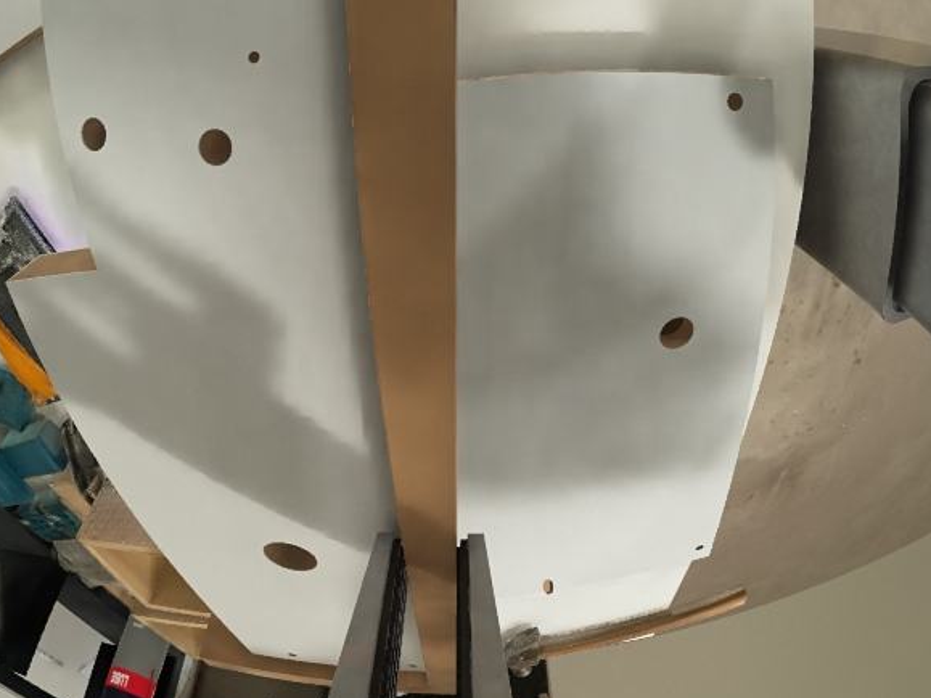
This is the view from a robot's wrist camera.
**Is the gripper going to be short of the teal block at pixel (2, 404) even after moving 5 cm in the direction it points? Write 1 for yes and 0 for no.**
1

**State the lateral offset of the teal block at pixel (2, 404) with respect to the gripper tips. I need it in centimetres. Round it.**
left: 33

